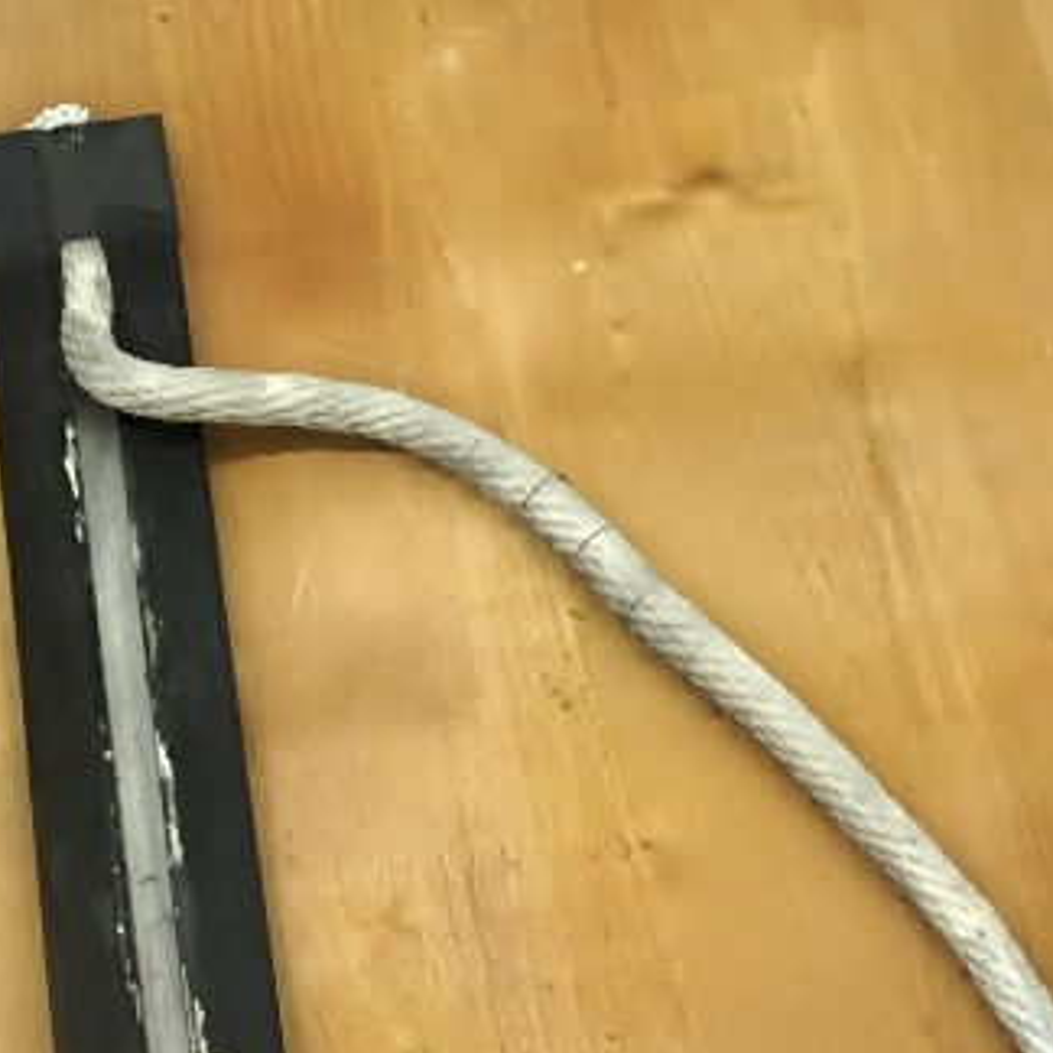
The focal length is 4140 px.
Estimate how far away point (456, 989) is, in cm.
127.0
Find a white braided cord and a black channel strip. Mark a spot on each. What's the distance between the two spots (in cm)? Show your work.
White braided cord: pixel (742, 700), depth ≈ 130.1 cm
Black channel strip: pixel (193, 983), depth ≈ 125.3 cm
Gap across the image ≈ 19.0 cm
Depth gap = 130.1 − 125.3 = 4.8 cm
Total distance = √(gap across the image² + depth gap²) = √(19.0² + 4.8²) = 19.6 cm
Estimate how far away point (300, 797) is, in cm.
130.5
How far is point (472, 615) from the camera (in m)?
1.337
